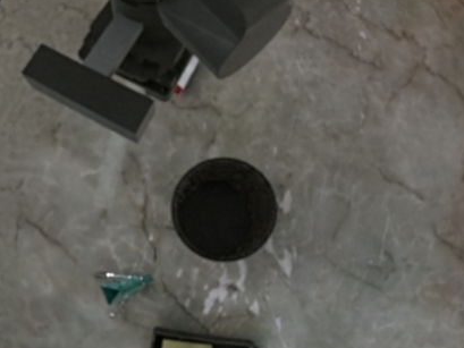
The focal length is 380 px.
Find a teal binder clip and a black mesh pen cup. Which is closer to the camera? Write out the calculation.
Teal binder clip: at (116, 293), depth ~ 32.9 cm
Black mesh pen cup: at (207, 220), depth ~ 39.3 cm
Compare the depths: 32.9 < 39.3
Closer to the camera: teal binder clip
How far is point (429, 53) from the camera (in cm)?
53.0
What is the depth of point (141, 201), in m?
0.392
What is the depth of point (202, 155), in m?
0.421
